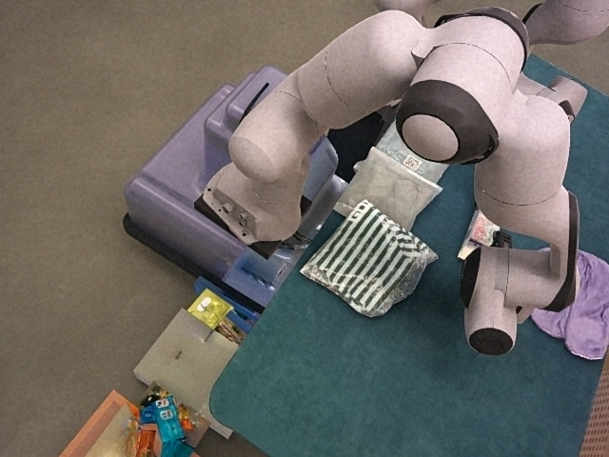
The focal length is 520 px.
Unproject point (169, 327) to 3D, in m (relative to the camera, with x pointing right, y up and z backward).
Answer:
(-0.425, -0.314, -1.657)

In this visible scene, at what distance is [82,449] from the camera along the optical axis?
1488 millimetres

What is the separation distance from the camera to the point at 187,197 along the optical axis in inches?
62.09

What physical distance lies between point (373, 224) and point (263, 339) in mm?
353

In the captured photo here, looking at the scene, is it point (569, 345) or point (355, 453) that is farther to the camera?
point (569, 345)

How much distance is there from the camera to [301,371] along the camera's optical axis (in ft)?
3.43

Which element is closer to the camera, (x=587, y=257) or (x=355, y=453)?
(x=355, y=453)

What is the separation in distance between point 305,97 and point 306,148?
0.13 m

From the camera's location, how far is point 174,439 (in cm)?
144.9

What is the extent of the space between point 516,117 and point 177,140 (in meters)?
1.25

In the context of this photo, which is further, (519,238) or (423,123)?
(519,238)

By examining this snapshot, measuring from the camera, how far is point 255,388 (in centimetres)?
101.5

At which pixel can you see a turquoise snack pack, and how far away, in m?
(168, 421), 1.462 m

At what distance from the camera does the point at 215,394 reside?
998 mm

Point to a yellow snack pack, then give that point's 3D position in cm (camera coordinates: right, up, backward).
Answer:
(203, 309), at (-30.8, -24.7, -159.3)

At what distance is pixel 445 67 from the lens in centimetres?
57.8

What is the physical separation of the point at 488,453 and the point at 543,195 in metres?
0.62

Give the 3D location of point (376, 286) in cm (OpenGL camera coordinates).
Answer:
(15.3, -12.2, -111.4)

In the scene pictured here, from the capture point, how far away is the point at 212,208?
1145 millimetres
